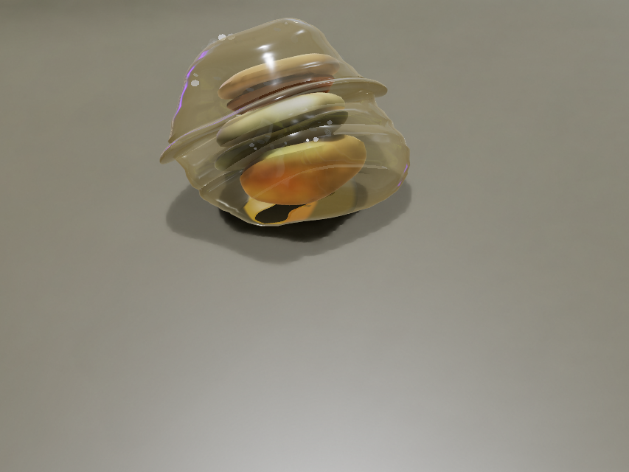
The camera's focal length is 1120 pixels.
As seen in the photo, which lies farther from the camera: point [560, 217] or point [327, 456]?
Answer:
point [560, 217]
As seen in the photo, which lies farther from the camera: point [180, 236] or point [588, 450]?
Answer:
point [180, 236]
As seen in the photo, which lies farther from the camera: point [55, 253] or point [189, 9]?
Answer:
point [189, 9]
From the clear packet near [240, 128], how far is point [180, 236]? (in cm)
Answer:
2.7
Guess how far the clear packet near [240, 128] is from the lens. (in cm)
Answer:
21.5
